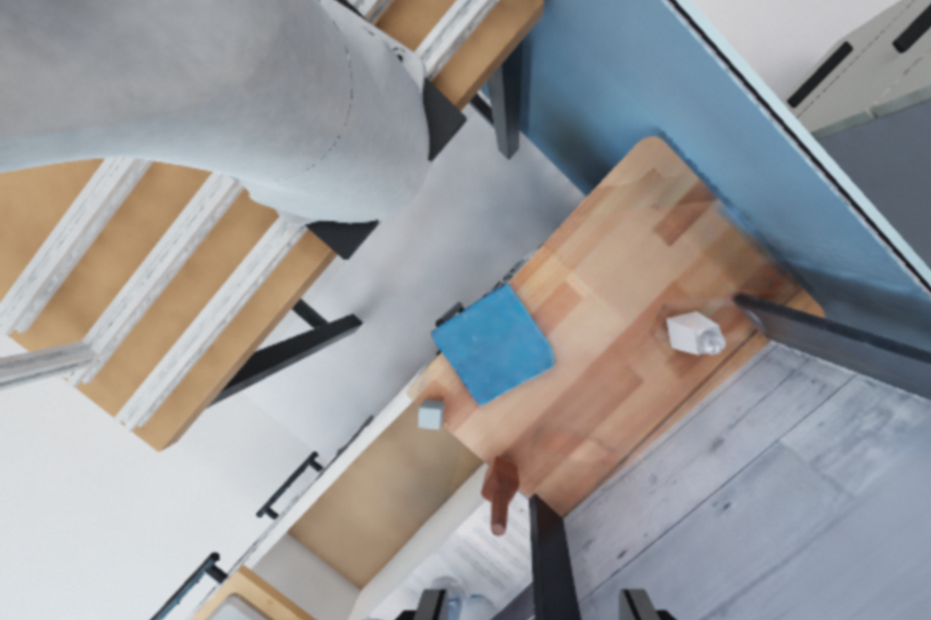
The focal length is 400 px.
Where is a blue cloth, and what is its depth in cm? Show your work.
Pixel: (492, 362)
Endpoints: (456, 371), (535, 320)
Span in the image = sqrt((535 - 456)^2 + (371 - 320)^2) = 94 px
Real span ≈ 10.5 cm
Depth = focal length * real span / span in the image = 400 * 10.5 / 94 = 44.7 cm
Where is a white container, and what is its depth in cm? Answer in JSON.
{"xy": [693, 330], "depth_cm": 39.4}
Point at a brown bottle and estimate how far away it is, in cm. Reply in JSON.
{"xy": [505, 484], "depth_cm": 42.8}
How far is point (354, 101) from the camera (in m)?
0.232
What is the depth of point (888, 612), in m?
0.211
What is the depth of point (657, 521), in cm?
37.5
